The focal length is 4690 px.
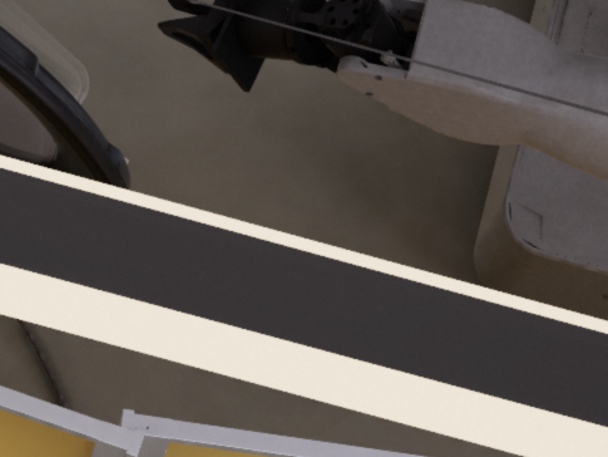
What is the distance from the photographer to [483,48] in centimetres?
411.4

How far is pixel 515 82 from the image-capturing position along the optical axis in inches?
161.72

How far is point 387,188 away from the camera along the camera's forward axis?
16.732 feet

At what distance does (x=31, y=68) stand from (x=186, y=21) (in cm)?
22.1

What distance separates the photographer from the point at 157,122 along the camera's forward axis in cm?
508.6

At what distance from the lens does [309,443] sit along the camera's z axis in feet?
11.71

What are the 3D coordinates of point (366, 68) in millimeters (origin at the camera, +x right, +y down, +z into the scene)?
(55, -140, 4107)

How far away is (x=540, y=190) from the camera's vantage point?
485.8 cm

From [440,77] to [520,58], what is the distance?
77mm

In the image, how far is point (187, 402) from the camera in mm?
5007

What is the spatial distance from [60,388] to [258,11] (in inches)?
36.18

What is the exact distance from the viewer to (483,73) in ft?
13.46

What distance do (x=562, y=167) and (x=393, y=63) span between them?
31.01 inches

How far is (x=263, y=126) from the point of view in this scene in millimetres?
5101

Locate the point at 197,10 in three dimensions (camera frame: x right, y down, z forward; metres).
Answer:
(-0.097, -0.198, 4.264)

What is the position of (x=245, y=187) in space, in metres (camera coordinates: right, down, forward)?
(-0.064, -0.044, 5.079)

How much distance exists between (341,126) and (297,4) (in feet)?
3.19
